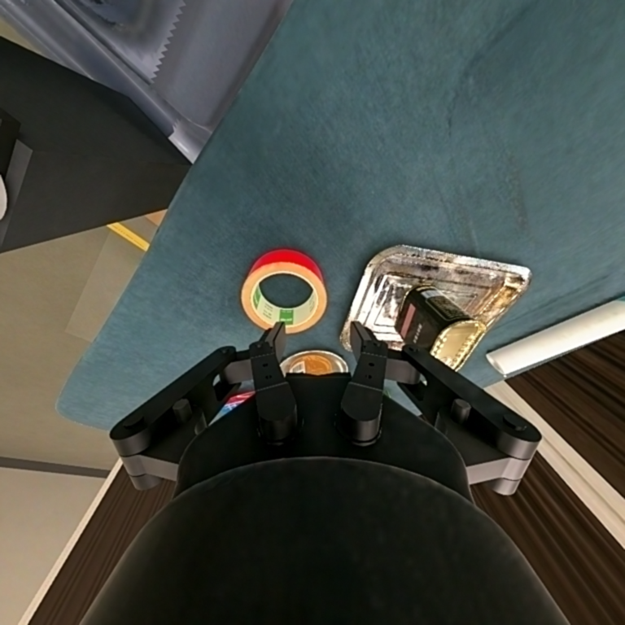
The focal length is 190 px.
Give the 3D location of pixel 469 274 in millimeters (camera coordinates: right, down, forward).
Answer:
(231, -55, 272)

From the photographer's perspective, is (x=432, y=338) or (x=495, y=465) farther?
(x=432, y=338)

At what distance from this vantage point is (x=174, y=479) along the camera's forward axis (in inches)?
2.38

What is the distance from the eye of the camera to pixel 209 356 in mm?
101

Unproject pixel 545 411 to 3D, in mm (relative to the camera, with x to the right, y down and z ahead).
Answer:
(648, 275, 517)

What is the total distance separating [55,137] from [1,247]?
13.8cm

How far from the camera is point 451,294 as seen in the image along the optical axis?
290 mm

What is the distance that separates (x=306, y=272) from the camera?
8.05 inches

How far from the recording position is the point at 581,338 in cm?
32.2

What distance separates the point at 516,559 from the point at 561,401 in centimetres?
86.4

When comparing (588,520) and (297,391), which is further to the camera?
(588,520)

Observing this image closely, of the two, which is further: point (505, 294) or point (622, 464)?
point (622, 464)

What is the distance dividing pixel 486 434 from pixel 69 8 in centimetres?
48.1

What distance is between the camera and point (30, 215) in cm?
20.7

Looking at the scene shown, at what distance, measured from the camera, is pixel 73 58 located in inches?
13.10

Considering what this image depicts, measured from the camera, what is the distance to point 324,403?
0.07m

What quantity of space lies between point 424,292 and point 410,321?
0.04 meters
